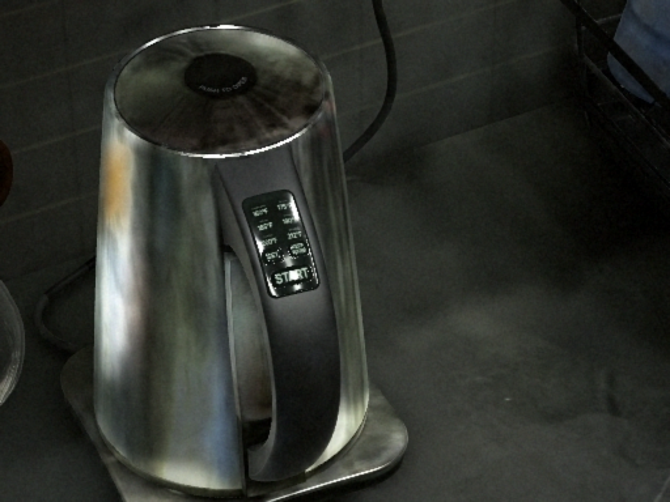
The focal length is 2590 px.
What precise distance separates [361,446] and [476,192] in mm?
259

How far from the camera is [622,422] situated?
58.13 inches

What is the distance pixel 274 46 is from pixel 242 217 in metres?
0.122

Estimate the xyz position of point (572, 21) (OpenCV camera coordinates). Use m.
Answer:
(0.154, -0.149, 1.679)

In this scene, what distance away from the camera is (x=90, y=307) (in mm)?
1556

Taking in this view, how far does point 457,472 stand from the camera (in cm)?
144.6

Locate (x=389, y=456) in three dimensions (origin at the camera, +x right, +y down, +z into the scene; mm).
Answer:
(30, 114, 1434)

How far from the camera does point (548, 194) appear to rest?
1.640 meters

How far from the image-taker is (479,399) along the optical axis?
1.492 metres

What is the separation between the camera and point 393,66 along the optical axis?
1.522m

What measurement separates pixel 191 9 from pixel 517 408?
11.87 inches

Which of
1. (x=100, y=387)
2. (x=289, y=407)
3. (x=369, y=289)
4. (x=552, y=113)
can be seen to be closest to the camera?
(x=289, y=407)

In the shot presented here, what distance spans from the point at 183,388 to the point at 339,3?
317mm

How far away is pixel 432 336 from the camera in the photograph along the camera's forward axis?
60.42 inches

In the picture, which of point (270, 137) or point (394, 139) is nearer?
point (270, 137)

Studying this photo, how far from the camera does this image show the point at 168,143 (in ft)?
4.239

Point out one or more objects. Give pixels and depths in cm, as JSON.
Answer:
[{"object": "black cable", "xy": [387, 35], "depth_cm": 150.0}, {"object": "black dish rack", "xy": [603, 37], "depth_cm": 155.8}, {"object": "silver electric kettle", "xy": [207, 182], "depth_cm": 129.0}]
